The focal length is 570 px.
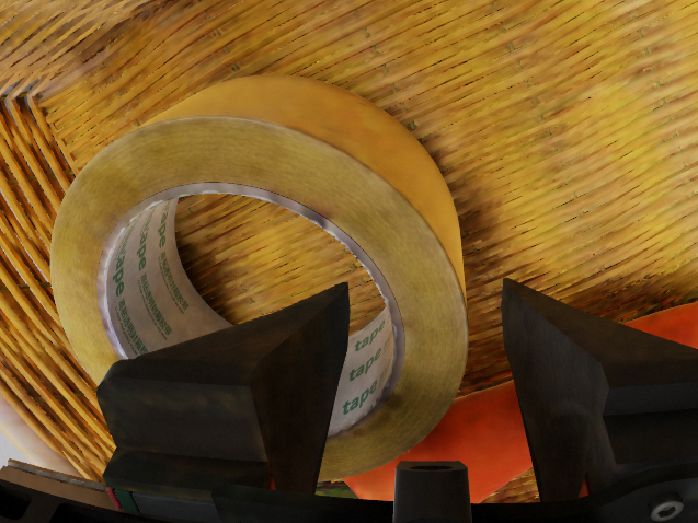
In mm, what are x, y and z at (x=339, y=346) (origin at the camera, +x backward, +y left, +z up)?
(-148, 3, -22)

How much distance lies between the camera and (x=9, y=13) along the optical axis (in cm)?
12.2

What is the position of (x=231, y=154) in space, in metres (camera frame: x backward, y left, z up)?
(-0.119, 0.025, 0.022)

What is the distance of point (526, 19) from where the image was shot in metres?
0.142

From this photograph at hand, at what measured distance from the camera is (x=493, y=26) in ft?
0.473

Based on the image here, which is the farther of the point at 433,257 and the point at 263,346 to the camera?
the point at 433,257

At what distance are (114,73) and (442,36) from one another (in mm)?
103

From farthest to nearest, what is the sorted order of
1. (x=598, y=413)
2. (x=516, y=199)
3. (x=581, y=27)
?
(x=516, y=199) → (x=581, y=27) → (x=598, y=413)

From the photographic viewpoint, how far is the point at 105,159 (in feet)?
0.405

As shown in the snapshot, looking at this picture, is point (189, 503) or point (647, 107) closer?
point (189, 503)

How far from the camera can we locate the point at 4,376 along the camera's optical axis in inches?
6.44

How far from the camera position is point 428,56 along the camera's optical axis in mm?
150

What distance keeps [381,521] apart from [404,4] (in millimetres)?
126

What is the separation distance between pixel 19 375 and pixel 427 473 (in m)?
0.155

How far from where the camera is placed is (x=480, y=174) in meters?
0.165

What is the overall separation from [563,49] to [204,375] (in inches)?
4.91

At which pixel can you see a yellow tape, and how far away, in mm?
(403,234), 122 mm

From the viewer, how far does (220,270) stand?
192mm
